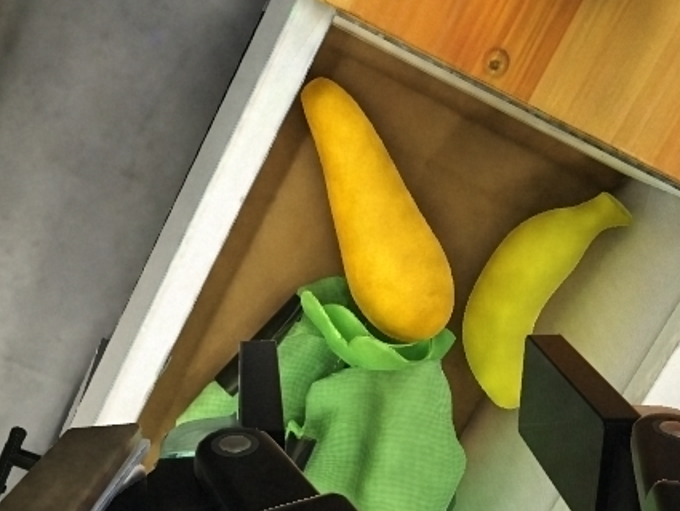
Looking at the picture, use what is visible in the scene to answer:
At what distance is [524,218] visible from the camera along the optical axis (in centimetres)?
36.6

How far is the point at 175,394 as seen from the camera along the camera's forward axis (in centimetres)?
35.5

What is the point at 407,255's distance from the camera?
31.6 centimetres

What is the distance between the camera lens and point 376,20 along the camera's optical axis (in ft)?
0.804

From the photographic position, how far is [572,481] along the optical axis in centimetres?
14.8

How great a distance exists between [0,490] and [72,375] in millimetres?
171

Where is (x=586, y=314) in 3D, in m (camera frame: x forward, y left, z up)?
(0.348, -0.098, -0.023)

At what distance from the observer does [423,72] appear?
1.073ft

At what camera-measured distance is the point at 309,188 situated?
0.340 metres

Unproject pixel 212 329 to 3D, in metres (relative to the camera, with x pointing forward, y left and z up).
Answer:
(0.350, 0.053, -0.030)

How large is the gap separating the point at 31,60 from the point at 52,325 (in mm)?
262

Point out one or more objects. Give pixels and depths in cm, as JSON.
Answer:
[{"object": "yellow banana", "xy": [495, 303], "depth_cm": 35.1}, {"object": "yellow squash", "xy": [400, 261], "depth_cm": 31.5}]

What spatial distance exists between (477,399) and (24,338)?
1.919ft

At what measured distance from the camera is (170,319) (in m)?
0.275
